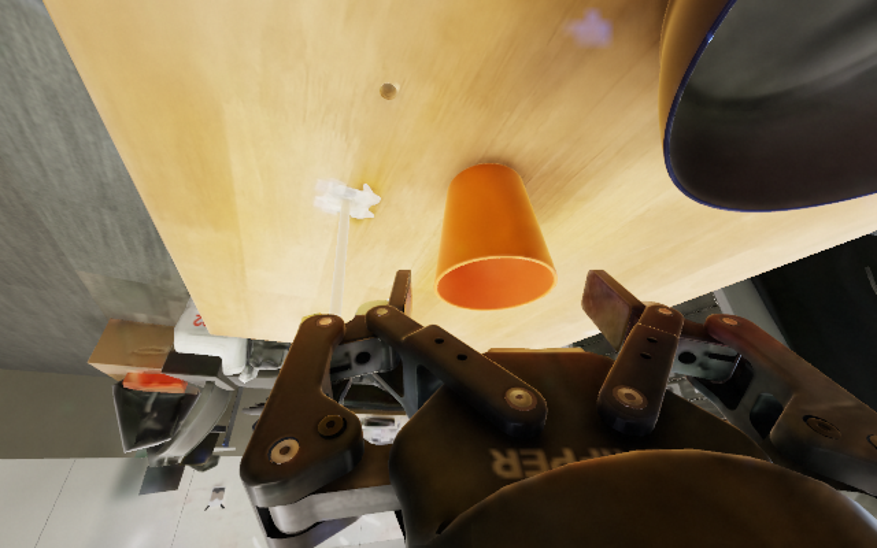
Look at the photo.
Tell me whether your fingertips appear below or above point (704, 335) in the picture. Above.
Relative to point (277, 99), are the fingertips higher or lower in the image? Lower.
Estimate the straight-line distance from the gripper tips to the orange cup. Roughly 36mm.
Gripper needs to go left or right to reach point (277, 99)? Left.
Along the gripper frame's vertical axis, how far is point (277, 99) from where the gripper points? Up: 85mm.
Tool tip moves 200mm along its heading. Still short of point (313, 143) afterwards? No.
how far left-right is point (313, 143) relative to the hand Left: 109mm.
